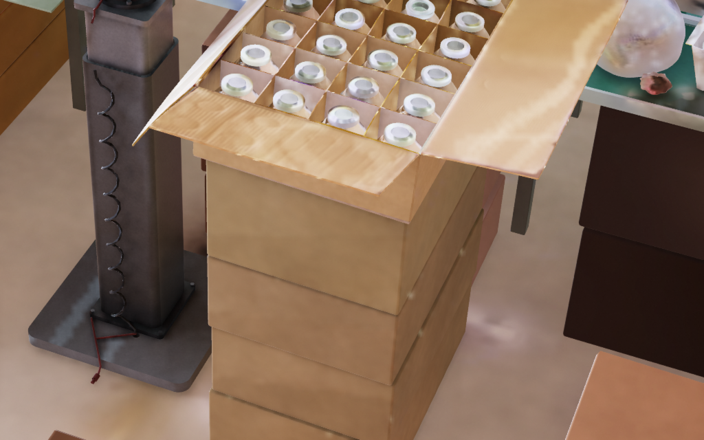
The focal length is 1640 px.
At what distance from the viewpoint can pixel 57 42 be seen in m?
4.674

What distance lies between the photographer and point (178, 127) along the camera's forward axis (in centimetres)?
281.7

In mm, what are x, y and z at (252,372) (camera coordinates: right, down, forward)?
(-210, 323, 3471)

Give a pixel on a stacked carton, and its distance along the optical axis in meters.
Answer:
(290, 304), 3.287 meters

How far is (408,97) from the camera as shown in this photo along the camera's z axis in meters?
3.043

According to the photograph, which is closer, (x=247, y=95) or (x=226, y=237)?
(x=247, y=95)

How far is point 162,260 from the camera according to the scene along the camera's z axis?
12.418 feet

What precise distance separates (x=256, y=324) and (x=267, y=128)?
0.615 metres

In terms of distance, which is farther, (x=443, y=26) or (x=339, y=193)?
(x=443, y=26)

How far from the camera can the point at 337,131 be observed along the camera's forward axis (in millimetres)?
2924

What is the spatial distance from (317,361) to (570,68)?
0.797 meters

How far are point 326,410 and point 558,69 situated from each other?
0.888 meters

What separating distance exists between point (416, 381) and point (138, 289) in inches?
28.39

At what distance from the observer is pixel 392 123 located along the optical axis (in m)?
3.021

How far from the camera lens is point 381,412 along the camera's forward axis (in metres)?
3.392

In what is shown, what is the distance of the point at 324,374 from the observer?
3.386m

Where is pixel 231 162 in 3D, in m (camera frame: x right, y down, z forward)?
(-0.227, -0.108, 3.080)

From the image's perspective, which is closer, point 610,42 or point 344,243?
point 344,243
